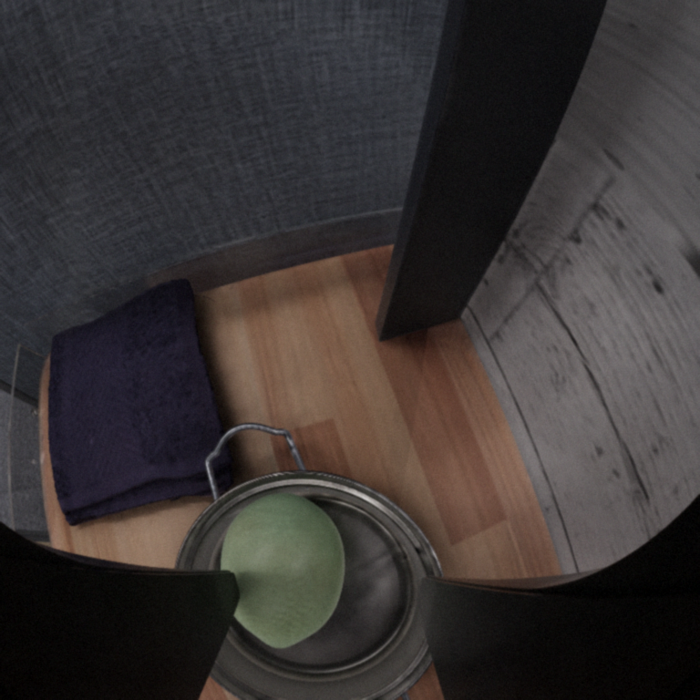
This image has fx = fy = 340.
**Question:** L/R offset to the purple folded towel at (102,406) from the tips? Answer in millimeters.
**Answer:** 113 millimeters to the left

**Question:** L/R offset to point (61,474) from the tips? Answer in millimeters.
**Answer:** 133 millimeters to the left

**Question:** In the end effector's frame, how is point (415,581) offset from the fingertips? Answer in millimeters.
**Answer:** 34 millimeters to the right, 30 millimeters down and 31 millimeters forward

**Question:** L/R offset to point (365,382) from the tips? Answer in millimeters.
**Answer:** 14 millimeters to the right

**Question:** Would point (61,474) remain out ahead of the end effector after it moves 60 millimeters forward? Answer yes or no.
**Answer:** no

